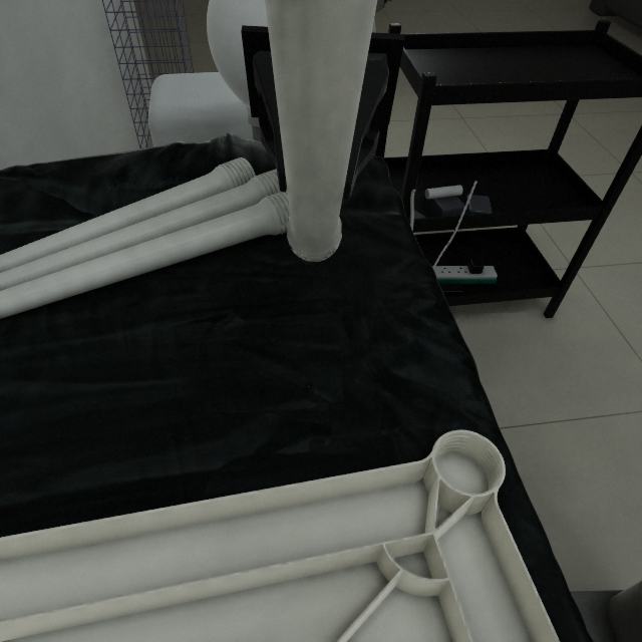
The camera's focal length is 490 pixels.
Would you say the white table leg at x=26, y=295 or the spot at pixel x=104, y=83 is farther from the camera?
The spot at pixel x=104, y=83.

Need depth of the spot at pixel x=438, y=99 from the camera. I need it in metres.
Roughly 1.025 m.

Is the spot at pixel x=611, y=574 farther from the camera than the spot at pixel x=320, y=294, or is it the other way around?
The spot at pixel x=611, y=574.

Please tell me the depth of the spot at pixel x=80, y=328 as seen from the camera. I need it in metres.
Roughly 0.543 m.

